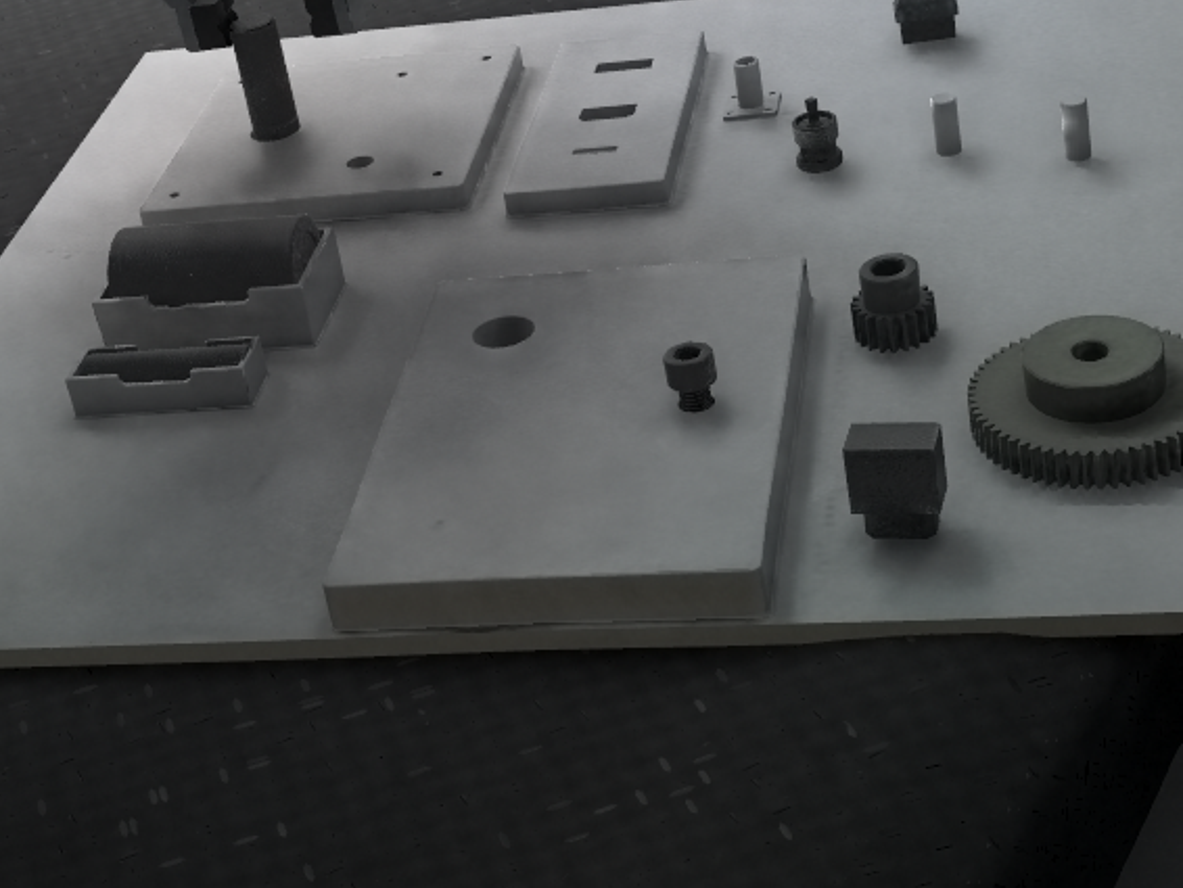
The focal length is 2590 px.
From where the picture was taken, the large grey gear at x=1119, y=393 is about sixty-two centimetres away.
In the depth comparison of the small grey screw at x=684, y=360 and the large grey cylinder at x=153, y=253, the closer one is the small grey screw.
The short grey cylinder at x=256, y=30 sits eighty-six centimetres from the camera.
